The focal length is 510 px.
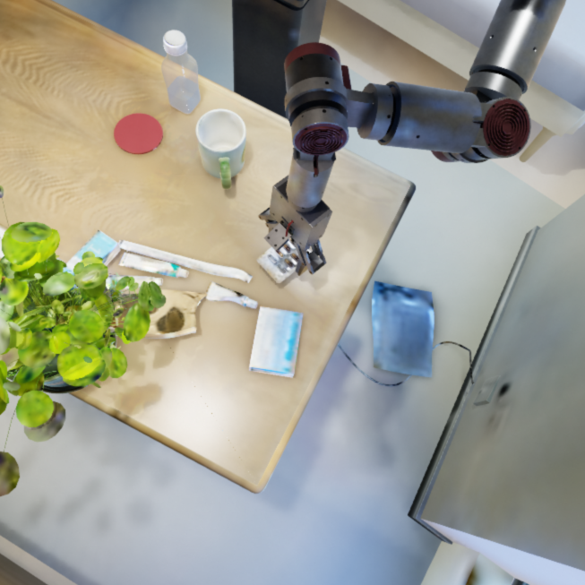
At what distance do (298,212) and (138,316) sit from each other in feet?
0.833

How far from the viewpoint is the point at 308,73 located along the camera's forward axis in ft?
1.777

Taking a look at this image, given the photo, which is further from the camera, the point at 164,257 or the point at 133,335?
the point at 164,257

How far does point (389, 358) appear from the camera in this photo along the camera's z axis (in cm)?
159.0

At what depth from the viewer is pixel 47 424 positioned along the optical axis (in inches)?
23.69

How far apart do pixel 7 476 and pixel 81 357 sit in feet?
0.476

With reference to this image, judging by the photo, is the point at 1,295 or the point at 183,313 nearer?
the point at 1,295

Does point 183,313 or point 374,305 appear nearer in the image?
point 183,313

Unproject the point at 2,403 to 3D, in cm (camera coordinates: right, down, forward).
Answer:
(-37.5, 14.3, 67.3)

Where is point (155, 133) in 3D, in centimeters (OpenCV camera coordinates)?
(-26.0, -30.3, 97.0)

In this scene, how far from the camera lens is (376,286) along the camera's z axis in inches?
65.80

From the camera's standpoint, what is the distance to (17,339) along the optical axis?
56.1 centimetres

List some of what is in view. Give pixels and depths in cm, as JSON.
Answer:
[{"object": "pale blue ceramic cup", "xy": [223, 134], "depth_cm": 95.3}, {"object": "red round coaster", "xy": [136, 125], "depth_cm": 97.1}, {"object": "green potted plant", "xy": [53, 343], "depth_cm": 62.8}, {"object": "clear plastic water bottle", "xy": [185, 69], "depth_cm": 88.9}, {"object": "blue packet", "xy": [404, 335], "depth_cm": 161.2}]

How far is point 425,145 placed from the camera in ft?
1.951

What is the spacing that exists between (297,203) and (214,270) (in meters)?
0.286

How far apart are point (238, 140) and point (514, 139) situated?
50.5cm

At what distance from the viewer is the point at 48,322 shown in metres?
0.676

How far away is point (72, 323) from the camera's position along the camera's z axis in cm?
64.2
